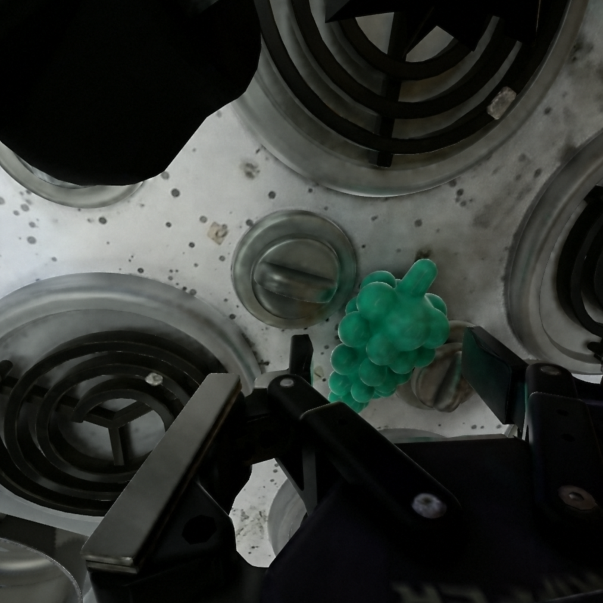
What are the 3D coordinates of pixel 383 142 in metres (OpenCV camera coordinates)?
(0.028, -0.054, 0.134)

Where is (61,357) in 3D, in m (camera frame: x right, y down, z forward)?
(-0.092, 0.022, 0.151)

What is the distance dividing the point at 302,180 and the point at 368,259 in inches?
1.78

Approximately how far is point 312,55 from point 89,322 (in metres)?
0.129

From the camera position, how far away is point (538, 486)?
71mm

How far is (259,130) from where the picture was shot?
136 millimetres

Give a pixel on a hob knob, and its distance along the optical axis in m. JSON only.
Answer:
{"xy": [291, 261], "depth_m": 0.156}

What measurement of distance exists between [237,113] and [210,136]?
0.51 inches

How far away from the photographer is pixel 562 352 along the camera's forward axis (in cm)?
20.3

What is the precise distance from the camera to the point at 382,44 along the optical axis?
0.135 m

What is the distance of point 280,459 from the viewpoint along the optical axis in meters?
0.118

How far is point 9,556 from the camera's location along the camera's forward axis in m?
0.303

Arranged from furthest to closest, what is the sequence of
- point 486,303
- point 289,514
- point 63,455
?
point 289,514
point 486,303
point 63,455

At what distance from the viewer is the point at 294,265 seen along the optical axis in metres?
0.157

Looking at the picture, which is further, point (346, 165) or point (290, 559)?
point (346, 165)

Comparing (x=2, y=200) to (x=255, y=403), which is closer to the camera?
(x=255, y=403)

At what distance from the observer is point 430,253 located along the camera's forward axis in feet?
0.580
